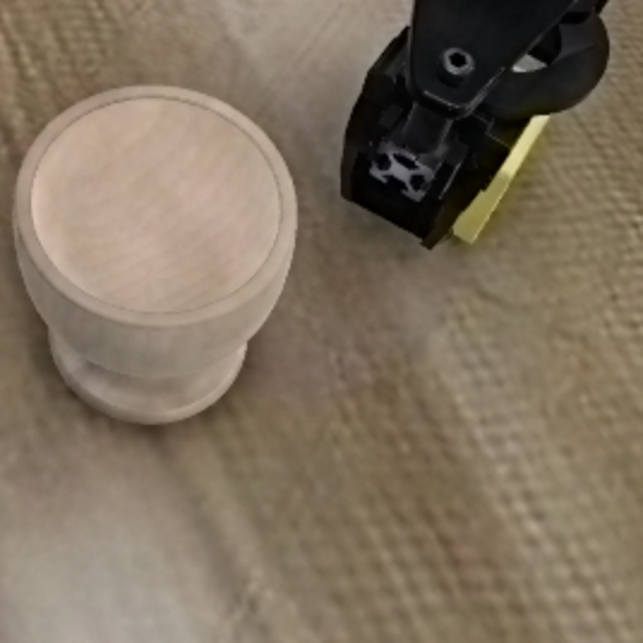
(1) which of the spot at column 514, row 399 and the spot at column 629, row 97 does the camera see from farther away
Solution: The spot at column 629, row 97
(2) Depth of the wooden cup at column 169, row 241 from the viewer in centimeters?
Solution: Approx. 20.4 centimeters
(3) Can you tell how far the spot at column 104, row 380 is from the camera in centimeters?
Solution: Approx. 21.4 centimeters
(4) distance from camera to the spot at column 219, row 622 in centimeters?
Solution: Approx. 20.6 centimeters
